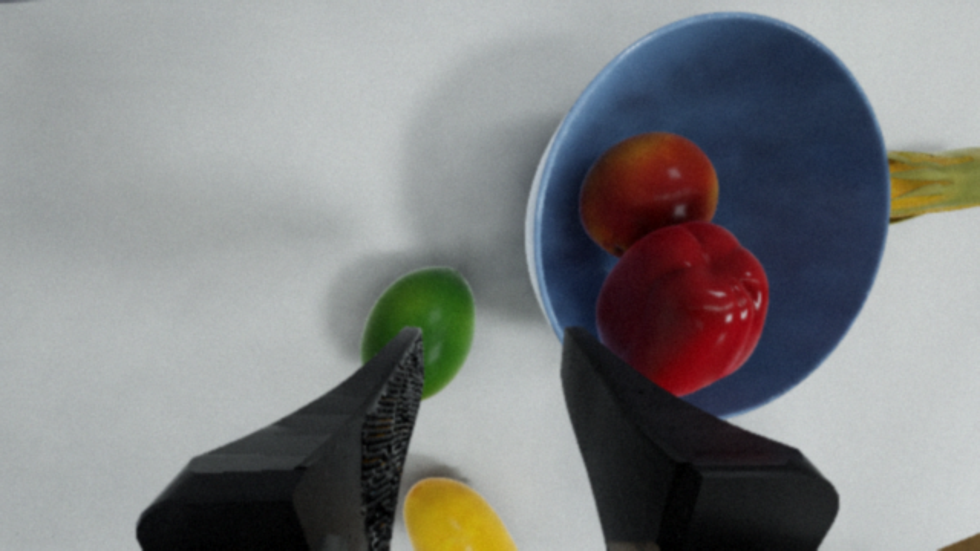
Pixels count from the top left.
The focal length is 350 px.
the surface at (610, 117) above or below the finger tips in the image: above
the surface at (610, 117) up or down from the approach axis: up
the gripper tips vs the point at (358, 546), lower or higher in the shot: higher
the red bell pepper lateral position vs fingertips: right: 0.082 metres
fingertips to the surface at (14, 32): 0.312 metres
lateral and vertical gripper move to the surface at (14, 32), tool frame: left: 0.258 metres; up: 0.115 metres
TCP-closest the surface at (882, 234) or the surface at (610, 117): the surface at (610, 117)
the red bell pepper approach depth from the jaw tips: 0.024 metres
